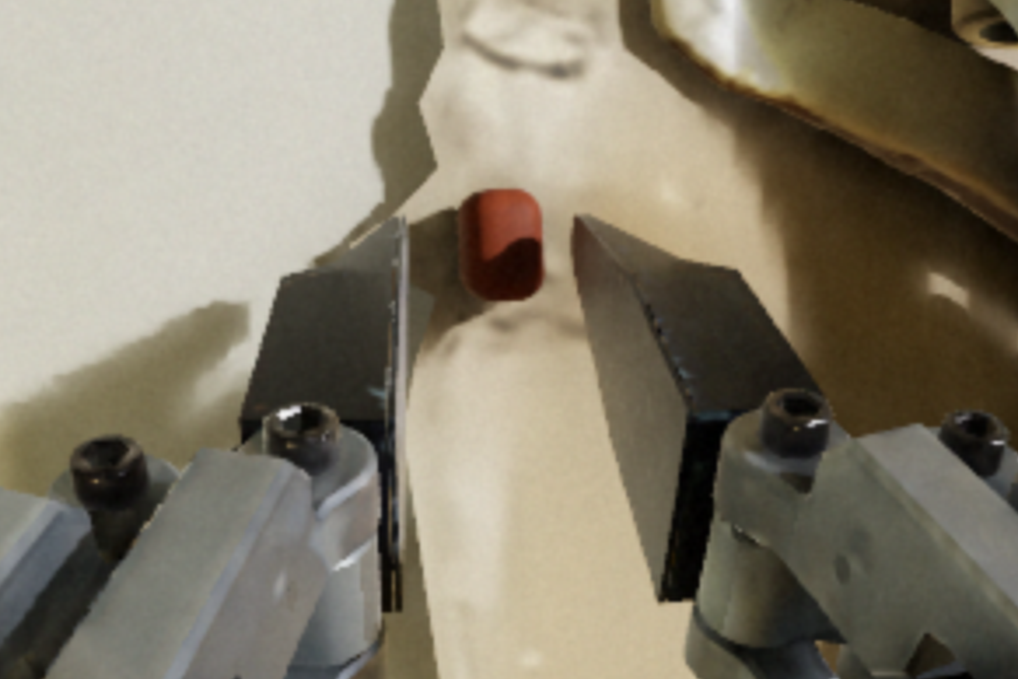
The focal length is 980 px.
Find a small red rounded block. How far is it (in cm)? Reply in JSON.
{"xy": [491, 229], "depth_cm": 13.3}
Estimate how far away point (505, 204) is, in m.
0.13
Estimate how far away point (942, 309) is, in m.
0.15
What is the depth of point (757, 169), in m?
0.15
